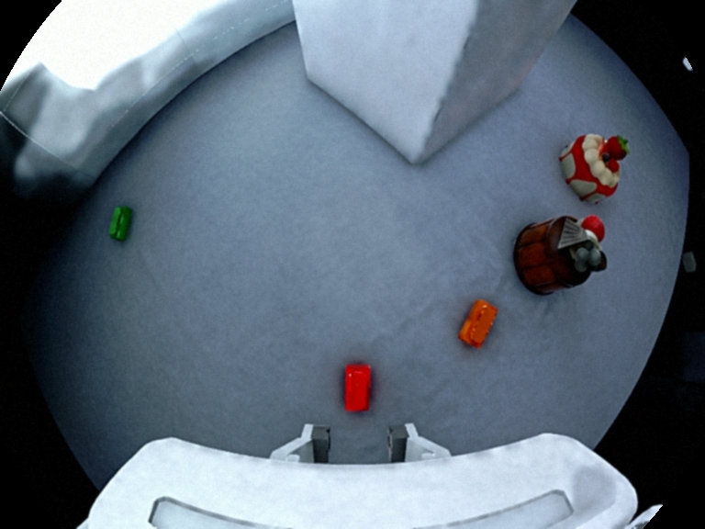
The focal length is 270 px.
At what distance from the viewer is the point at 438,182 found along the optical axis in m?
0.199

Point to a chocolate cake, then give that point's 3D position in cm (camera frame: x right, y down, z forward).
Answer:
[560,244], at (13.6, -1.3, 14.1)

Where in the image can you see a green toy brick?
(117, 230)

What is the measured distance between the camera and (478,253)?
7.49 inches

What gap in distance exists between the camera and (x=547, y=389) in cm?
17.3

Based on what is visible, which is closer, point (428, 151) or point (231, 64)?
point (428, 151)

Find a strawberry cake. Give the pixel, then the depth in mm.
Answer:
(587, 180), 174 mm

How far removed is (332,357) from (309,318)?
32mm

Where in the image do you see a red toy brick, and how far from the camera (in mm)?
(362, 394), 164 mm

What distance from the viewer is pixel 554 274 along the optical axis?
14.9 cm

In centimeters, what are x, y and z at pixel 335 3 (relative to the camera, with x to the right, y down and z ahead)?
(-1.0, -15.5, 10.7)

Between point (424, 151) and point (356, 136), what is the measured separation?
60mm

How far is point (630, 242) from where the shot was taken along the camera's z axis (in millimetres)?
190

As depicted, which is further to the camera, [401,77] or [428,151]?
[428,151]

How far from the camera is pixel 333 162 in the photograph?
0.661ft

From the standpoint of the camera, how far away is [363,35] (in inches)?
4.70

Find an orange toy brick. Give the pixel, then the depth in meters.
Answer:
(475,327), 0.169 meters

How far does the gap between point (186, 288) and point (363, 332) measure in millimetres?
143

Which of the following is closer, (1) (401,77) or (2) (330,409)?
(1) (401,77)

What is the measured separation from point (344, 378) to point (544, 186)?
0.238m

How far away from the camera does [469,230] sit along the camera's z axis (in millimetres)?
193

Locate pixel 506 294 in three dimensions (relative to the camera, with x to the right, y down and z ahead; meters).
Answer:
(0.119, 0.023, 0.186)
